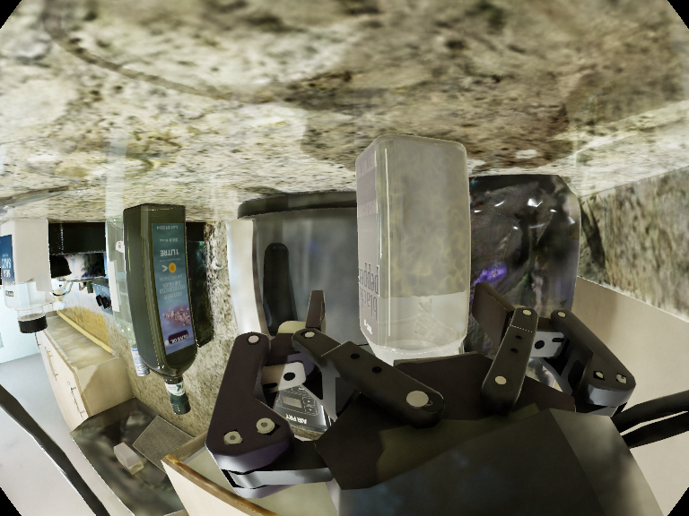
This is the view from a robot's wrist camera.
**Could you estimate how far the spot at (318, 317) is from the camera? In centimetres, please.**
12.4 cm, roughly.

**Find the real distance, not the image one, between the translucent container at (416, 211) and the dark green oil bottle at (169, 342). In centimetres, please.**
Straight line: 34.2 cm.

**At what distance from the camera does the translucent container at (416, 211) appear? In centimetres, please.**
13.3 cm from the camera.

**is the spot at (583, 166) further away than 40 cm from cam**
No

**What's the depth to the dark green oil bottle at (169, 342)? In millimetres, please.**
310 mm.

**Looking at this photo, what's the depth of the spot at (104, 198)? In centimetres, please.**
About 21.6 cm.

